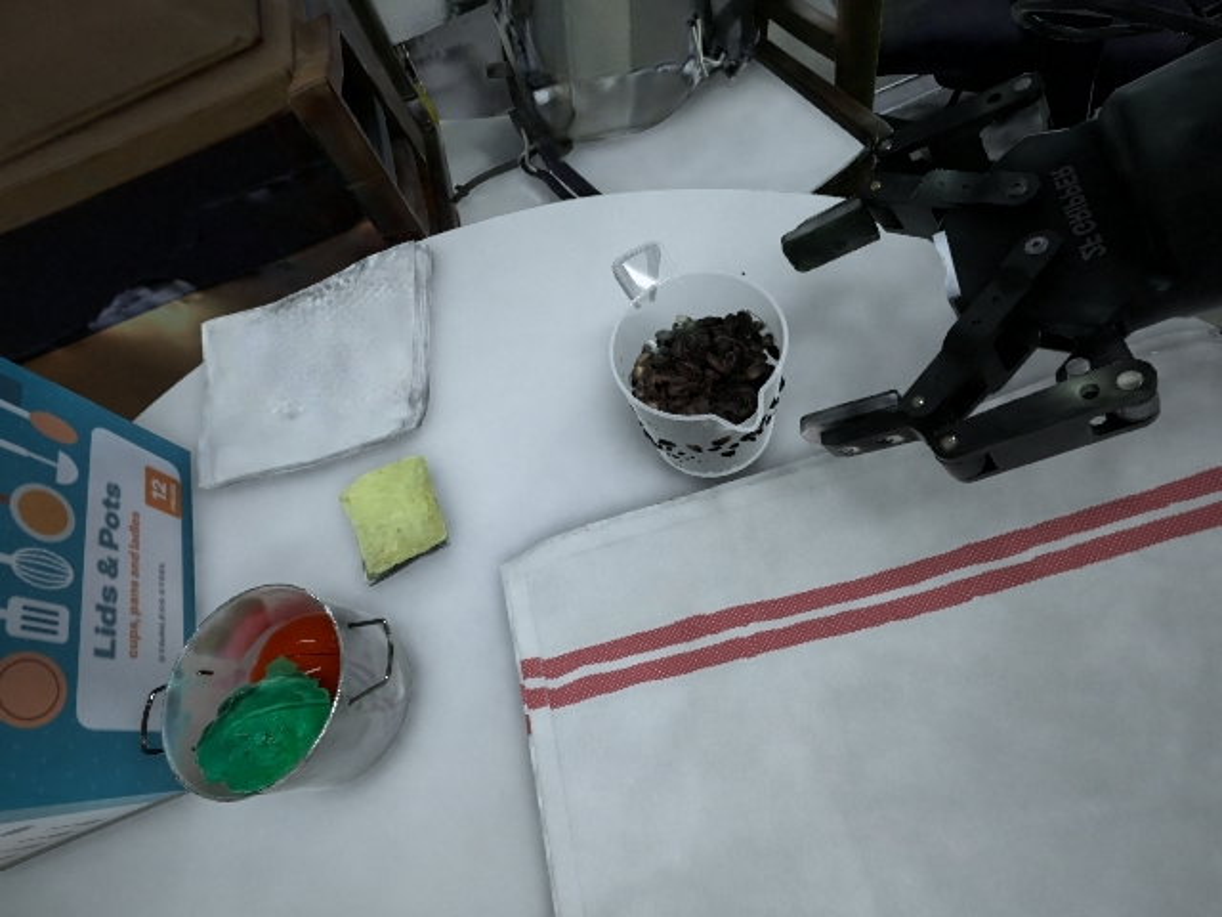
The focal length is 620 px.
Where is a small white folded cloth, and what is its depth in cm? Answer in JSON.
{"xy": [277, 381], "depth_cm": 43.4}
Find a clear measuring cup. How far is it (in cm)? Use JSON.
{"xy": [695, 300], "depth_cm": 31.8}
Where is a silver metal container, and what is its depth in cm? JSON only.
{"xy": [224, 660], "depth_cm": 32.0}
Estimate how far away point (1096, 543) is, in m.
0.285
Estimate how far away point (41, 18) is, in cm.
56.1
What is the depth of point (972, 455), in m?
0.194
